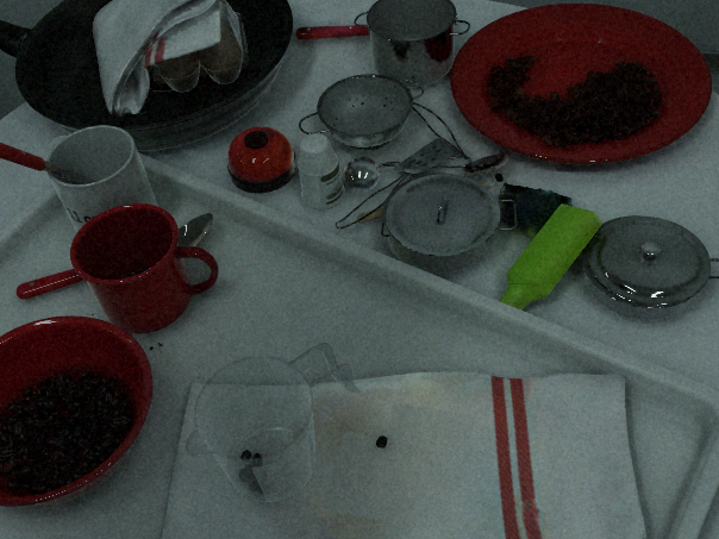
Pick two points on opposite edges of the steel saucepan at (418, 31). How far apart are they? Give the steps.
True size ~ 10.6 cm
Edge pixels: (373, 66), (454, 5)
Size in the image = sqrt((454 - 373)**2 + (66 - 5)**2) = 101 px
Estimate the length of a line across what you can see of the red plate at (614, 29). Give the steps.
True size ~ 25.8 cm
Edge pixels: (450, 83), (711, 83)
Size in the image = 711 - 450 = 261 px
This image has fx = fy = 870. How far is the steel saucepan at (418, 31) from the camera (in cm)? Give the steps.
Depth = focal length * true size / size in the image = 870 * 10.6 / 101 = 91.3 cm
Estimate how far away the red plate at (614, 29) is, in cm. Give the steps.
Depth = focal length * true size / size in the image = 870 * 25.8 / 261 = 86.0 cm
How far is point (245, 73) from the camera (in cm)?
99.3
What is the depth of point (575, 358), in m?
0.679
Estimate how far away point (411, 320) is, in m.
0.737
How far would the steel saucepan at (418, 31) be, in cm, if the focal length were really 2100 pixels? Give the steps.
Depth = focal length * true size / size in the image = 2100 * 10.6 / 101 = 220.4 cm
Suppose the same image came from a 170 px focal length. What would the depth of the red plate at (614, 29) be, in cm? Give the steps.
Depth = focal length * true size / size in the image = 170 * 25.8 / 261 = 16.8 cm
